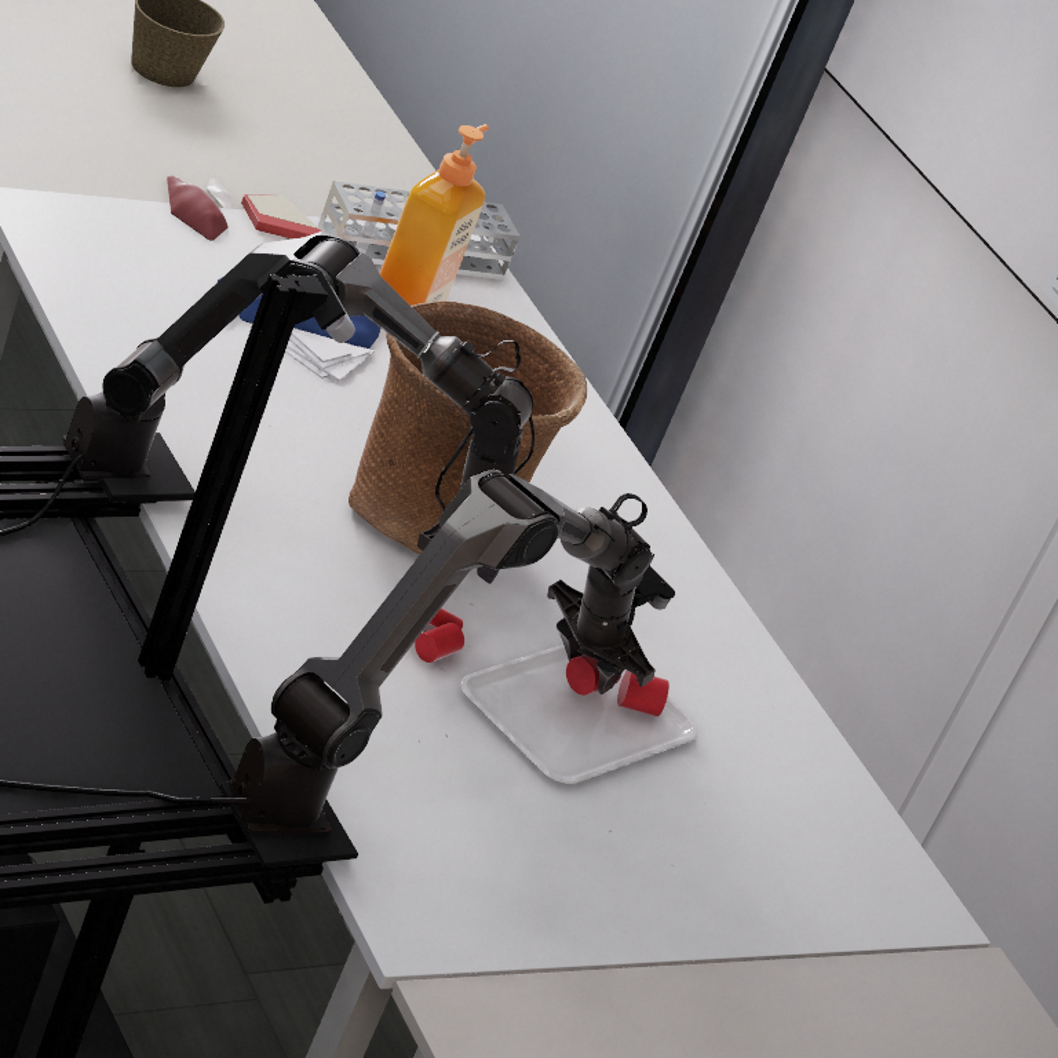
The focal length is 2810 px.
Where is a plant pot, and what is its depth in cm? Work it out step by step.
Location: (156, 39)
Edges: (132, 43), (216, 43)
Span in pixels = 216 - 132 = 84 px
Real span ≈ 12.6 cm
Distance = focal length × real span / span in pixels = 2810 × 12.6 / 84 = 421.5 cm
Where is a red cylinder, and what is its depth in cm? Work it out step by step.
Location: (436, 642)
Edges: (416, 652), (462, 633)
Span in pixels = √((462 - 416)² + (652 - 633)²) = 50 px
Real span ≈ 5.9 cm
Distance = focal length × real span / span in pixels = 2810 × 5.9 / 50 = 331.6 cm
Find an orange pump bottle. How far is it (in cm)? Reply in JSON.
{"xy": [442, 218], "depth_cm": 379.8}
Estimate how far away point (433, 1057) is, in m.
2.778
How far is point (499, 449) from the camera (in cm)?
315.1
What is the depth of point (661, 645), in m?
3.484
